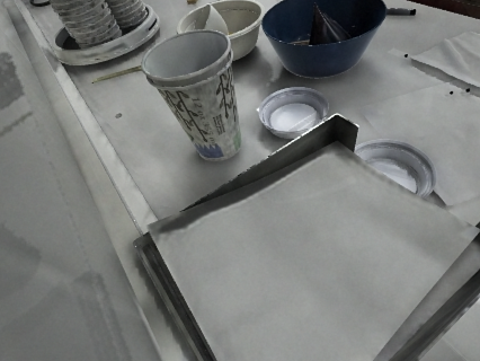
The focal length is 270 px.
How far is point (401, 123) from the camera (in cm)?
33.9
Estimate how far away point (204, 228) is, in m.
0.167
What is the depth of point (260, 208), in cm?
18.2
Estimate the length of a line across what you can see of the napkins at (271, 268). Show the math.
Real span: about 13.1 cm
Opposite edges: (194, 206), (378, 353)
Span in the image = sqrt((378 - 194)^2 + (353 - 206)^2) = 236 px
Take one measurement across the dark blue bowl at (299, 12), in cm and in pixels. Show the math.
Real span: about 16.5 cm
Opposite edges: (273, 49), (386, 11)
Span in the image = sqrt((386 - 273)^2 + (49 - 11)^2) = 119 px
